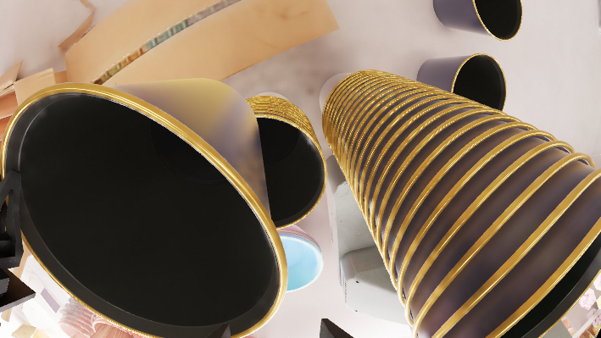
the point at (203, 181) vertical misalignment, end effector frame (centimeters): up by 2.8
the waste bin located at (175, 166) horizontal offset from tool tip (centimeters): left by 16.9
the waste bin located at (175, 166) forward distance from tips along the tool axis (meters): 0.309
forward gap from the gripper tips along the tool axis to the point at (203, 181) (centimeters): 31.6
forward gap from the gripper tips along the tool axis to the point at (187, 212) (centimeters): 25.2
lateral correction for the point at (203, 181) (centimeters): left by 12.2
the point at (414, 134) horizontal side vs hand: right
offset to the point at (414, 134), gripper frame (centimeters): right by 14.4, up by 10.2, forward by 13.9
